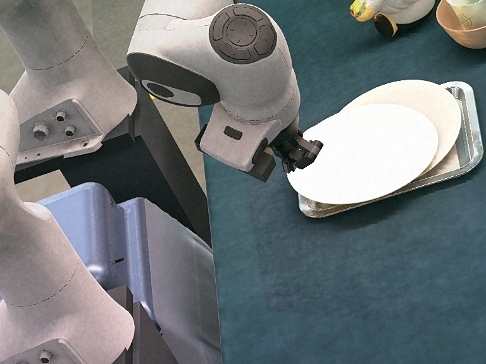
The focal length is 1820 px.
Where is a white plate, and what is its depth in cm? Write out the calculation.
Pixel: (369, 140)
Edges: (287, 178), (435, 129)
Span in the image = sqrt((435 - 287)^2 + (178 - 129)^2) = 156 px
Physical span: about 20.9 cm
Depth = focal length * physical span / span in the image = 1820 * 20.9 / 156 = 243.8 cm
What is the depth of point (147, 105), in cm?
282.3
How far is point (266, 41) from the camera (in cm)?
190.4
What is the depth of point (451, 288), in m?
2.241
